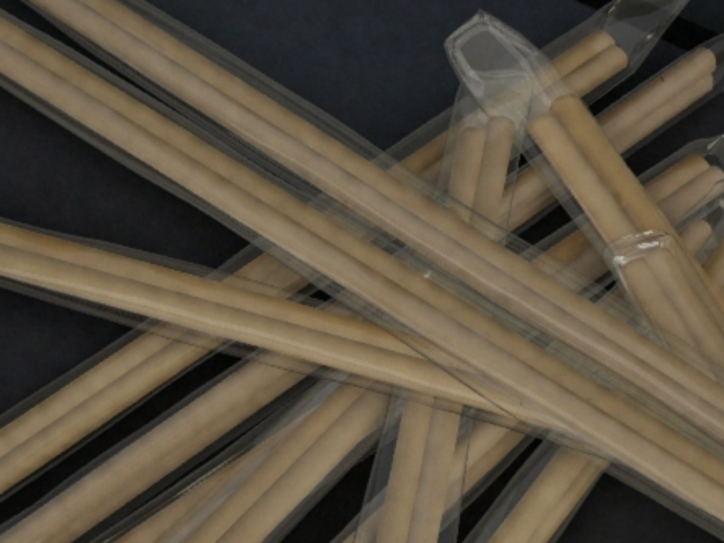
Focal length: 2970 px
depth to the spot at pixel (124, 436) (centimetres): 52.7
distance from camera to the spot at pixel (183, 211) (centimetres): 56.1
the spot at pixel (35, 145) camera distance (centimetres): 57.2
